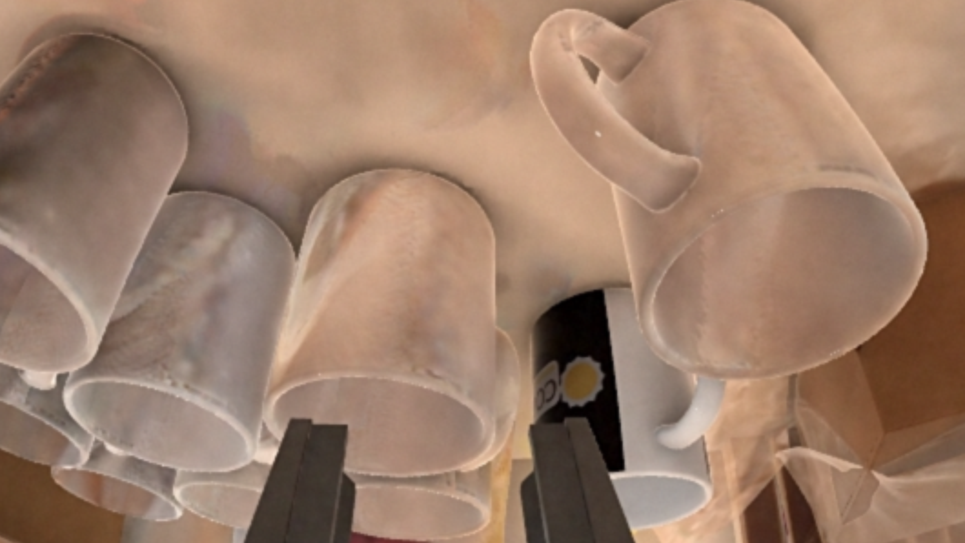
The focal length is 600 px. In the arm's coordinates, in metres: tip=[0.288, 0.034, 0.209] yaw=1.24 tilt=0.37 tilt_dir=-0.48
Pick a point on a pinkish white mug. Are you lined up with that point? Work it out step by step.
Pinkish white mug: at (414, 379)
Where the gripper would land: (456, 112)
Gap right in the image ≈ -0.009 m
Gap up in the image ≈ -0.027 m
Image right, in the arm's axes = (cos(yaw), sin(yaw)) = (cos(1.24), sin(1.24)) = (0.325, 0.946)
Image up, in the arm's axes = (-sin(yaw), cos(yaw)) = (-0.946, 0.325)
Move = gap right · image right + gap up · image up = -0.009 · (0.325, 0.946) + (-0.027) · (-0.946, 0.325) = (0.023, -0.017) m
Goal = tip + move = (0.288, 0.034) + (0.023, -0.017) = (0.311, 0.017) m
Length of the move = √(0.023² + (-0.017)²) = 0.029 m
Lined up (within 0.02 m)? 0.029 ≥ 0.02, so no
